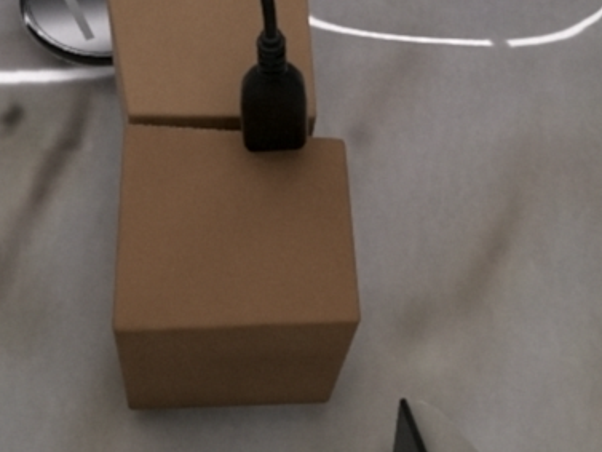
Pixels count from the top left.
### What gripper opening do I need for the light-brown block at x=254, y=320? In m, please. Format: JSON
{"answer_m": 0.056}

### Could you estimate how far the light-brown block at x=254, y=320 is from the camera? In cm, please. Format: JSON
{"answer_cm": 19.2}

